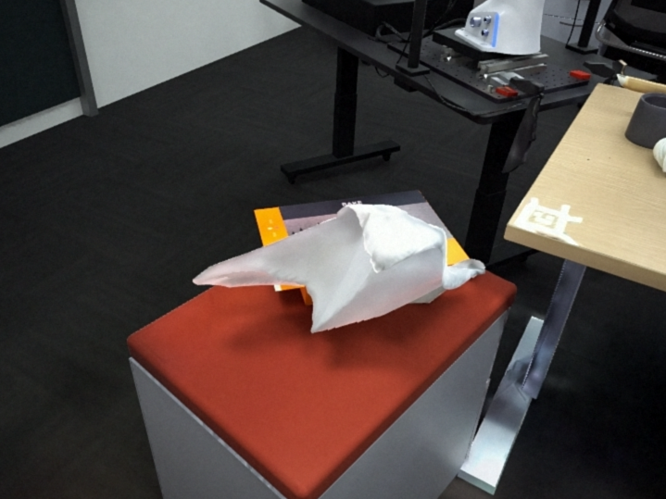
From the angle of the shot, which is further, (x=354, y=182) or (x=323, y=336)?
(x=354, y=182)

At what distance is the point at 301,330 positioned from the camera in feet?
3.06

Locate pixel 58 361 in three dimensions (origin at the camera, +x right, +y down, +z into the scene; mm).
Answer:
(-757, 309, 1594)

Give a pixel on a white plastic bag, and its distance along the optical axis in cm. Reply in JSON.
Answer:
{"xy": [382, 273], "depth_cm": 75.2}

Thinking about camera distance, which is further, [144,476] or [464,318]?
[144,476]

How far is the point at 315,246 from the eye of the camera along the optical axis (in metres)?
0.83

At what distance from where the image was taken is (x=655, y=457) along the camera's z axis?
1.42 meters

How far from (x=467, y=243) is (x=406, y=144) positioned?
1.05 m

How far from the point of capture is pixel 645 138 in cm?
109.5

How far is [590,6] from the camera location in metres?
1.60

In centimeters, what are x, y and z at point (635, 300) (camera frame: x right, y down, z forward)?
(99.0, 16.7, 190.2)

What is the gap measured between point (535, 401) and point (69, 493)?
1163 mm

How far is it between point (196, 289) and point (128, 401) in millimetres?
462

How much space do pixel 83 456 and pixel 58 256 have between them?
2.767 ft

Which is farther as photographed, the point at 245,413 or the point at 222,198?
the point at 222,198

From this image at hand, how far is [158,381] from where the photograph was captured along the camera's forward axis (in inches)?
35.01

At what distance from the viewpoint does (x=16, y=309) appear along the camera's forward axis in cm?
175.4

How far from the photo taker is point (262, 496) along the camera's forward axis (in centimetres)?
79.4
